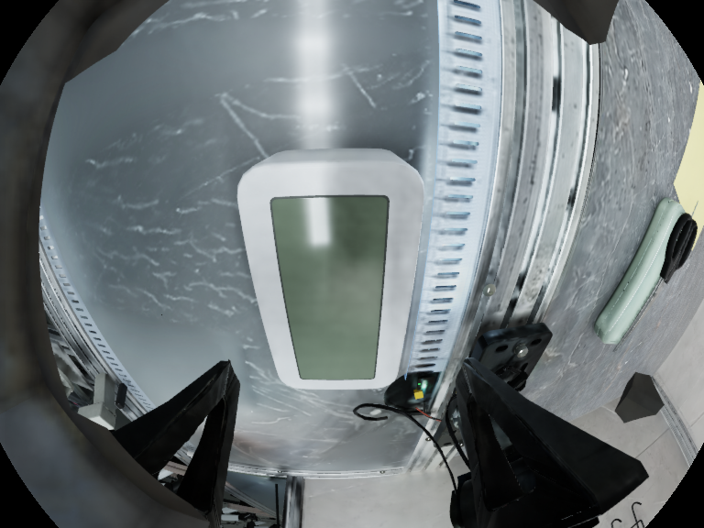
- pixel (x=153, y=232) camera range: 15.1 centimeters
- depth reading for pixel (x=349, y=388): 15.9 centimeters
- farther from camera (the pale green case seen at (x=651, y=255) vs pixel (x=71, y=290)): pixel (x=71, y=290)
- pixel (x=419, y=91) distance from viewpoint: 11.7 centimeters
- shallower of pixel (x=279, y=412) and pixel (x=511, y=354): pixel (x=511, y=354)
- line length the pale green case seen at (x=651, y=255) to pixel (x=349, y=388): 30.8 centimeters
- pixel (x=317, y=422) observed depth: 27.1 centimeters
